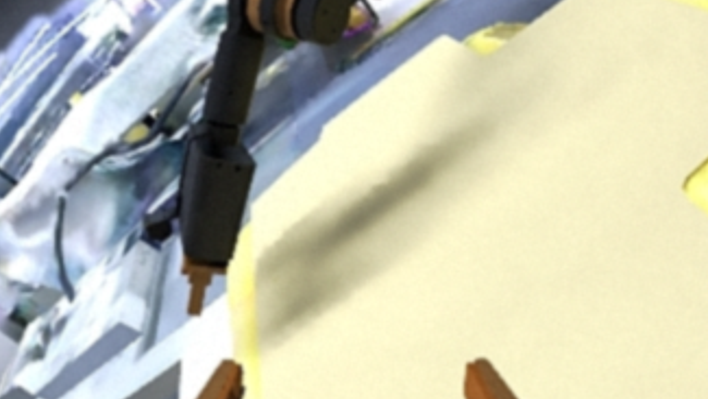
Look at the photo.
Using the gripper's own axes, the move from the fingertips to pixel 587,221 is 15.8 centimeters to the right, 2.2 centimeters up and 15.6 centimeters forward.
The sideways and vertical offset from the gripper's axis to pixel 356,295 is 0.5 centimeters to the right and 5.8 centimeters down.
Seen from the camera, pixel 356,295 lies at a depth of 40.6 centimeters.
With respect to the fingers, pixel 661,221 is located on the right.
